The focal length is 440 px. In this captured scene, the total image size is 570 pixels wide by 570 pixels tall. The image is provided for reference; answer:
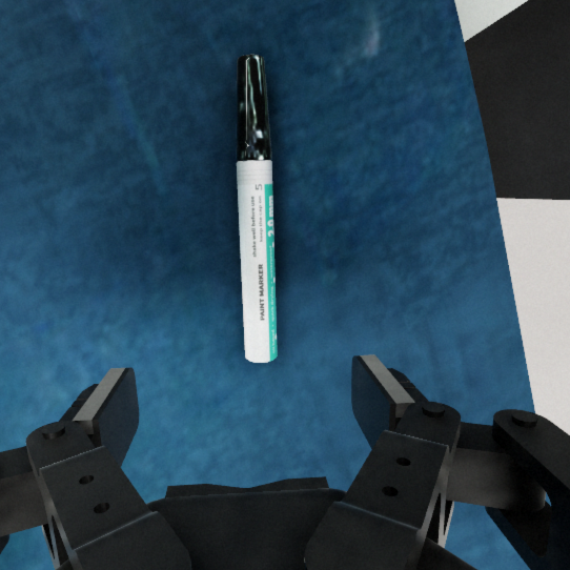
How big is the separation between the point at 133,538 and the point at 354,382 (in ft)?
0.33

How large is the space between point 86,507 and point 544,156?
386 millimetres

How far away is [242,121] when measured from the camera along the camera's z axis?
0.19 meters

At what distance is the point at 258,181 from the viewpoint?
7.73 inches

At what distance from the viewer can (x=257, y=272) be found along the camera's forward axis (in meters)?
0.20

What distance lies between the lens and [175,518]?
0.238 feet

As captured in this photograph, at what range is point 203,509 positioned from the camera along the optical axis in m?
0.07

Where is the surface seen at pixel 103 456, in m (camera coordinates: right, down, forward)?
(-0.035, 0.033, 0.080)

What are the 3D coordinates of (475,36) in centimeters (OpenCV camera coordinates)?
(15.5, -20.6, 38.3)

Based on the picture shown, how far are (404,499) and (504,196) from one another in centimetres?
40.7

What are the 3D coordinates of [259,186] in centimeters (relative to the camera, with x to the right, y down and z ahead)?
(-1.3, -4.4, 19.7)

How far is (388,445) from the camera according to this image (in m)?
0.08

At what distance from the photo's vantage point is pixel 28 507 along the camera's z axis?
9.2cm

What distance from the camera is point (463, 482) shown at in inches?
4.02

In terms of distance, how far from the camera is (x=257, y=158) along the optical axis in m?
0.19
